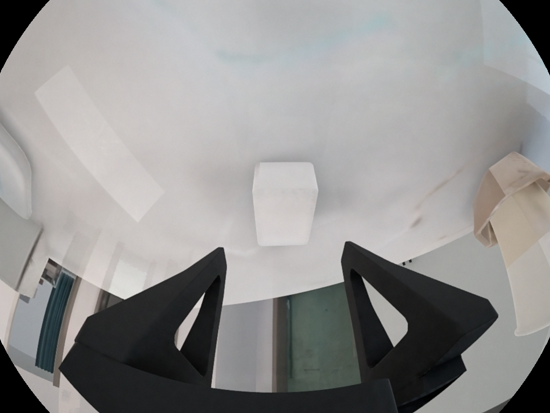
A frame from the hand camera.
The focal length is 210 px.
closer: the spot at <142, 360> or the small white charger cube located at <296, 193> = spot at <142, 360>
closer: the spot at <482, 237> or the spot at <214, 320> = spot at <214, 320>
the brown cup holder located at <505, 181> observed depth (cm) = 9
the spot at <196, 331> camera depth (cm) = 8
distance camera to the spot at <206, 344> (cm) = 7
